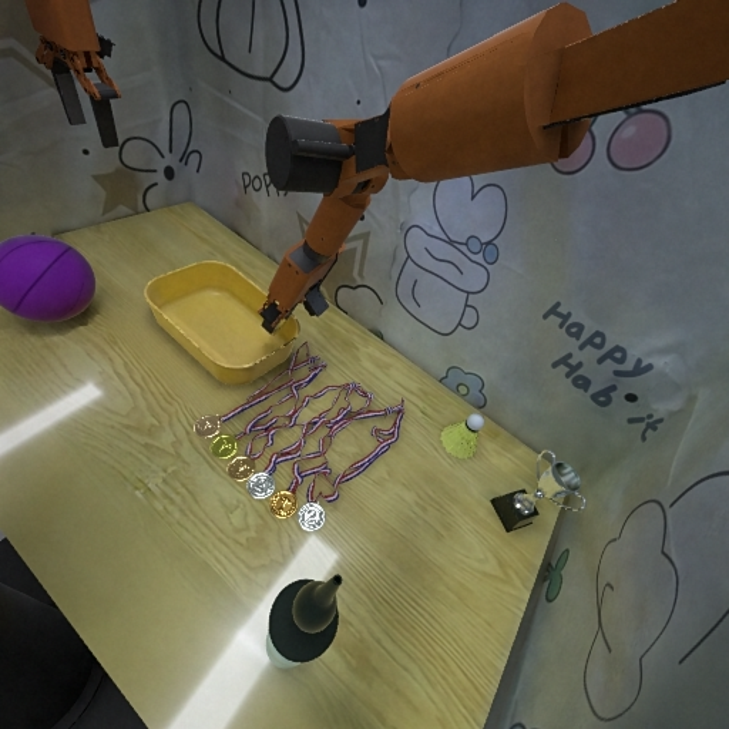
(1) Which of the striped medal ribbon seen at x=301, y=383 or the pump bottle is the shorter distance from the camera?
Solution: pump bottle
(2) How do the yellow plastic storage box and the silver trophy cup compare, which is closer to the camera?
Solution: silver trophy cup
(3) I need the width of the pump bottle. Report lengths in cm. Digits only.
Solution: 5.5
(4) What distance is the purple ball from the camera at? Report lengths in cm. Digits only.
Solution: 53.5
